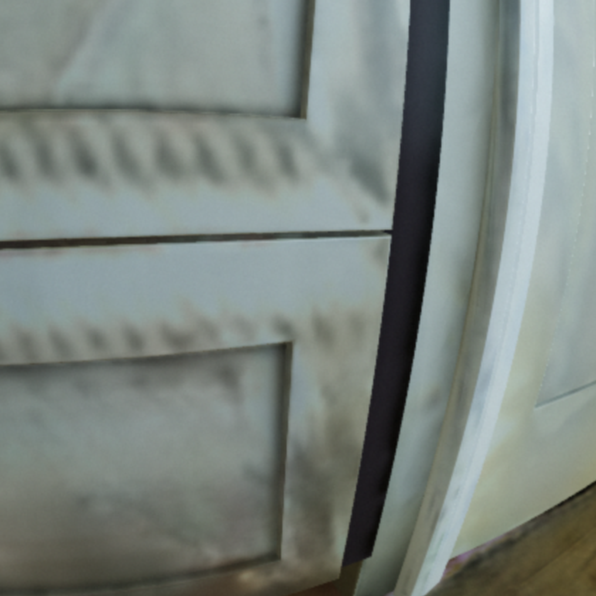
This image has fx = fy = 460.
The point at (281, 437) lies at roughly 272 millimetres from the camera.
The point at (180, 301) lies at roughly 209 millimetres from the camera.
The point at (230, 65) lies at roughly 186 millimetres from the camera.
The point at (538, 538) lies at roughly 508 millimetres from the camera.
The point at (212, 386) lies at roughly 241 millimetres from the camera.
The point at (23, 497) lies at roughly 218 millimetres from the camera.
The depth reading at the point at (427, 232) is 278 millimetres.
